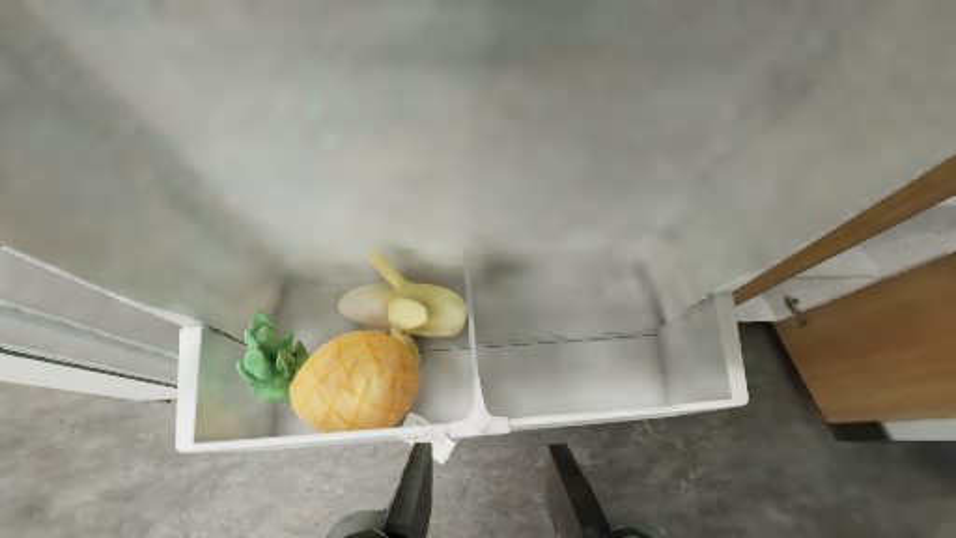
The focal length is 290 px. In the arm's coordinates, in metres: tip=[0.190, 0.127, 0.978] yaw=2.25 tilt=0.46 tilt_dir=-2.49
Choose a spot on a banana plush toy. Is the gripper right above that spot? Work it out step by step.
Banana plush toy: pixel (430, 309)
Going straight down, the gripper lands at: (474, 443)
Error right in the image ≈ -0.048 m
Error up in the image ≈ 0.117 m
Image right, in the arm's axes = (cos(yaw), sin(yaw)) = (cos(2.25), sin(2.25)) = (-0.628, 0.778)
Image up, in the arm's axes = (-sin(yaw), cos(yaw)) = (-0.778, -0.628)
Move = error right · image right + error up · image up = -0.048 · (-0.628, 0.778) + 0.117 · (-0.778, -0.628) = (-0.061, -0.111) m
Goal = tip + move = (0.190, 0.127) + (-0.061, -0.111) = (0.129, 0.016) m
Distance to move = √((-0.061)² + (-0.111)²) = 0.127 m
Lined up (within 0.02 m)? 0.127 ≥ 0.02, so no
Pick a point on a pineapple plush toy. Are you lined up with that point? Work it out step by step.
Pineapple plush toy: pixel (344, 389)
Going straight down, the gripper lands at: (474, 443)
Error right in the image ≈ -0.098 m
Error up in the image ≈ 0.041 m
Image right, in the arm's axes = (cos(yaw), sin(yaw)) = (cos(2.25), sin(2.25)) = (-0.628, 0.778)
Image up, in the arm's axes = (-sin(yaw), cos(yaw)) = (-0.778, -0.628)
Move = error right · image right + error up · image up = -0.098 · (-0.628, 0.778) + 0.041 · (-0.778, -0.628) = (0.030, -0.102) m
Goal = tip + move = (0.190, 0.127) + (0.030, -0.102) = (0.220, 0.025) m
Distance to move = √(0.030² + (-0.102)²) = 0.106 m
Lined up (within 0.02 m)? 0.106 ≥ 0.02, so no
